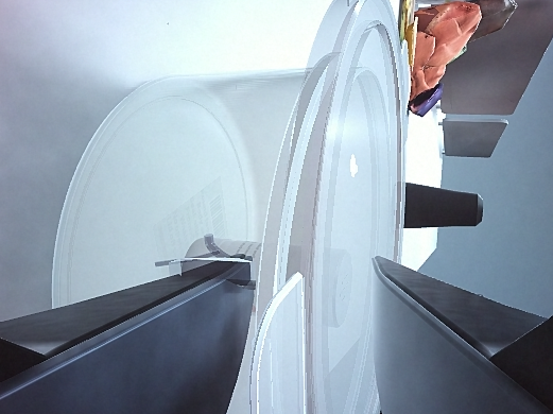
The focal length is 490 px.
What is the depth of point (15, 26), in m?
0.122
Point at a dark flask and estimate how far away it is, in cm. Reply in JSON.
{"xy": [424, 211], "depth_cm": 87.0}
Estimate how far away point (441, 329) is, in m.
0.051
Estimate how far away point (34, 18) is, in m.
0.127
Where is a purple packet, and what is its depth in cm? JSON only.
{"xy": [420, 107], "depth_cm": 102.0}
